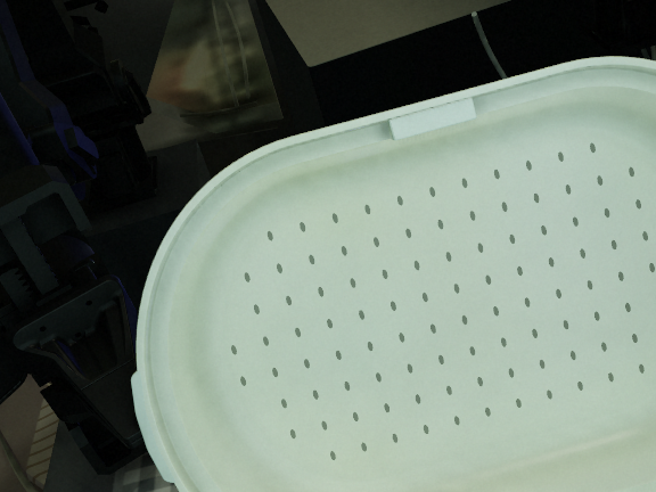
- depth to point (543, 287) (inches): 18
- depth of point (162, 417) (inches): 17
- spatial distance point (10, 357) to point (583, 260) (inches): 12
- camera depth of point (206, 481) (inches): 17
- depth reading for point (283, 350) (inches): 18
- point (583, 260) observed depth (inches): 18
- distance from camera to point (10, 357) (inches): 19
